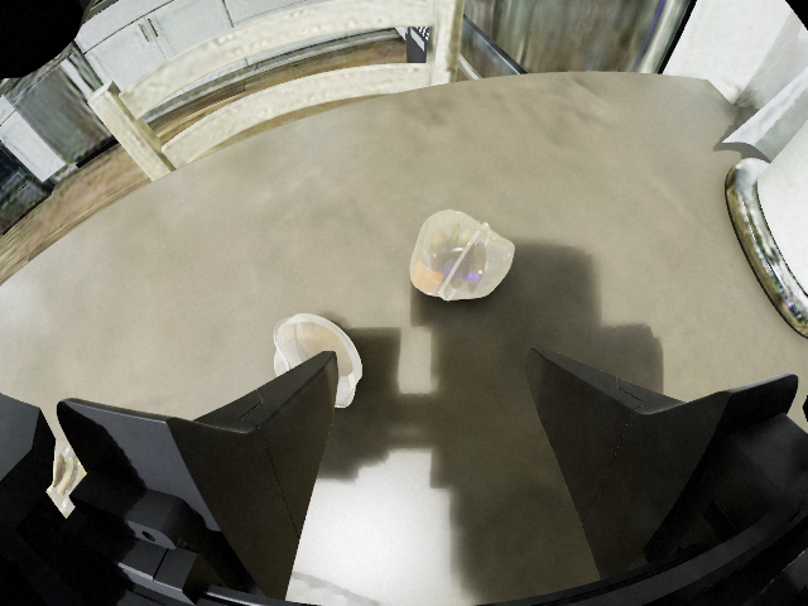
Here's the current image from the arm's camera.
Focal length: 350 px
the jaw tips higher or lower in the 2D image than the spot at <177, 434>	higher
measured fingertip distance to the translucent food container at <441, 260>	5.3 cm
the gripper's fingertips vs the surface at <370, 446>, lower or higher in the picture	higher
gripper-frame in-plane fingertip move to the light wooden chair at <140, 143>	left by 33.1 cm, up by 13.4 cm
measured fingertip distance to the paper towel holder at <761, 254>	26.7 cm
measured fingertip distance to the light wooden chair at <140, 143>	44.7 cm
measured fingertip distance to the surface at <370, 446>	6.8 cm
